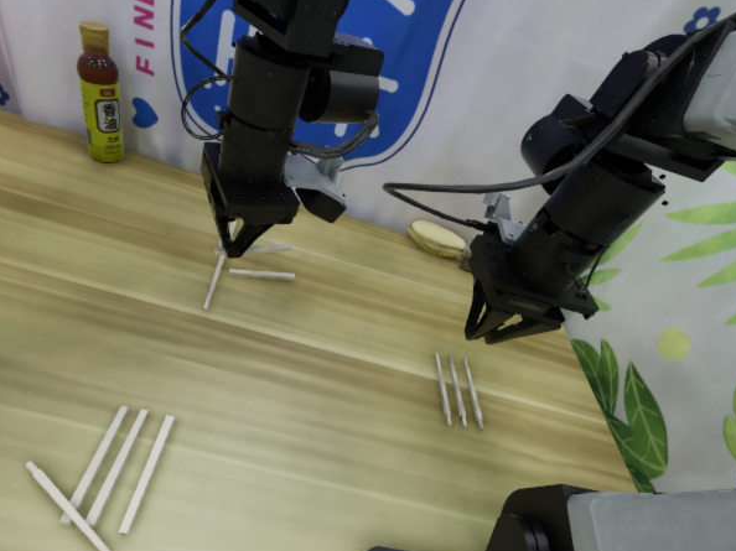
(1) As seen in the photo, which lies farther from the camera: the utensil at (439, 240) or pixel (205, 381)?
a) the utensil at (439, 240)
b) pixel (205, 381)
Solution: a) the utensil at (439, 240)
(2) As seen in the photo, which lies farther from the camera: pixel (1, 431) or pixel (254, 291)?
a) pixel (254, 291)
b) pixel (1, 431)
Solution: a) pixel (254, 291)
(3) As seen in the photo, which lies farther from the camera: pixel (123, 357) or the condiment bottle at (93, 92)?
a) pixel (123, 357)
b) the condiment bottle at (93, 92)
Solution: b) the condiment bottle at (93, 92)
(4) As seen in the photo, which lies farther from the camera: pixel (705, 539) or pixel (445, 5)?
a) pixel (705, 539)
b) pixel (445, 5)
Solution: b) pixel (445, 5)
(5) Tell me how far into the scene pixel (164, 180) sits, measured from the camera.
a) 29.6 cm
b) 15.6 cm
c) 56.0 cm
d) 8.3 cm
Solution: c) 56.0 cm
